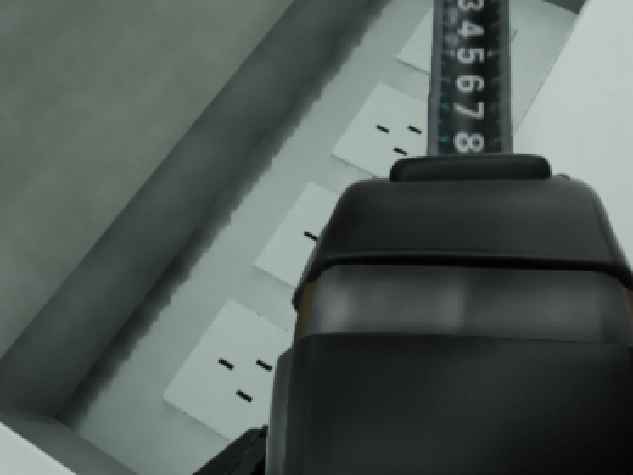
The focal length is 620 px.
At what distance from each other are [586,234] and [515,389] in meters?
0.021

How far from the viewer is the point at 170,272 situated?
289mm

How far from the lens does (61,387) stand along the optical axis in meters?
0.266

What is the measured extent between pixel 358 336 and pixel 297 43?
0.821 ft

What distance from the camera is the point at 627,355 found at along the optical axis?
0.193 ft

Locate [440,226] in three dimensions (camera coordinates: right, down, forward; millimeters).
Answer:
(15, -1, 72)

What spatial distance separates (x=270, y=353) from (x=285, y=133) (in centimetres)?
10.9

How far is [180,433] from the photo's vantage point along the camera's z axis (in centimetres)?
26.1

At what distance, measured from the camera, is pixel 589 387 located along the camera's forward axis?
58mm

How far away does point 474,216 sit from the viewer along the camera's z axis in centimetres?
7.3

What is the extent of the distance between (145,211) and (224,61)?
0.066 m

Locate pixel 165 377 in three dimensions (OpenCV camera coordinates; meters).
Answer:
(-0.060, 0.057, 0.271)

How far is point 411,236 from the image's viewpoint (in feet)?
0.236

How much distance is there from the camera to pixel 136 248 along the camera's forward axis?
10.36 inches

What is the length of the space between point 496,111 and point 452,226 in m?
0.101

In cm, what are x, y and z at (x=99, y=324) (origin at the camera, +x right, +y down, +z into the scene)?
(-8.5, 3.5, 26.7)

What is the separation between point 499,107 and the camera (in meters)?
0.162
